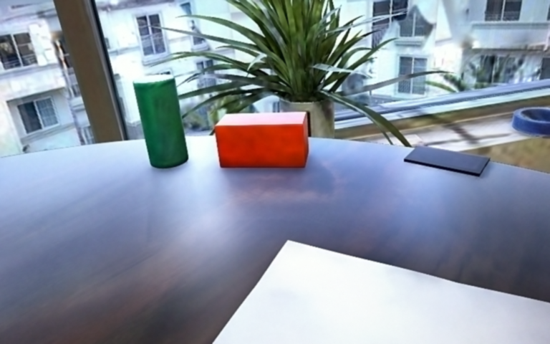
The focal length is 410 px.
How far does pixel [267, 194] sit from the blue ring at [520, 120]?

30.0 inches

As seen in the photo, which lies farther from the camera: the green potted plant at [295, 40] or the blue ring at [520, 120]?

the blue ring

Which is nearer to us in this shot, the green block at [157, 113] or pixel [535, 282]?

pixel [535, 282]

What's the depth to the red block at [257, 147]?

10.9 inches

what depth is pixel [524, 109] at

33.9 inches

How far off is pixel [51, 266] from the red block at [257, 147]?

5.5 inches

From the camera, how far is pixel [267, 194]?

9.7 inches

